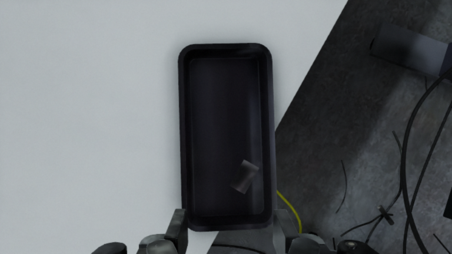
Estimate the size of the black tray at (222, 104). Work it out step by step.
True size ≈ 23.6 cm
Edges: (225, 43), (230, 230)
Apparent size = √((230 − 225)² + (230 − 43)²) = 187 px
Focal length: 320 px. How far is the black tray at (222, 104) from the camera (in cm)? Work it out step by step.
Distance from the camera = focal length × true size / apparent size = 320 × 23.6 / 187 = 40.4 cm
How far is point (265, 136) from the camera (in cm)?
41.4
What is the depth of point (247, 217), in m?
0.414
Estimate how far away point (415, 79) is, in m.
1.252
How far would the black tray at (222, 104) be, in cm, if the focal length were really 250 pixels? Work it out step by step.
Distance from the camera = focal length × true size / apparent size = 250 × 23.6 / 187 = 31.6 cm
